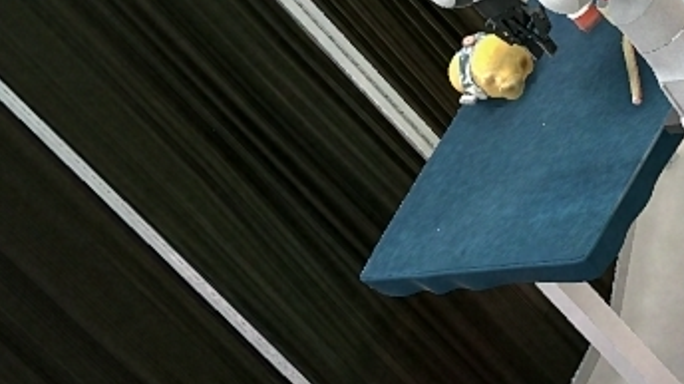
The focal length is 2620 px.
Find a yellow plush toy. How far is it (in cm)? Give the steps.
Pixel: (492, 66)
Opposite edges: (486, 34), (494, 97)
Apparent size = sqrt((494 - 486)^2 + (97 - 34)^2) = 64 px
Actual size ≈ 11.4 cm
Distance from the camera = focal length * actual size / apparent size = 2620 * 11.4 / 64 = 466.7 cm
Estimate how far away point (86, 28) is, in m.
4.522
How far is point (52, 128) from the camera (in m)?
4.461
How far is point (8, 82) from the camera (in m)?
4.414
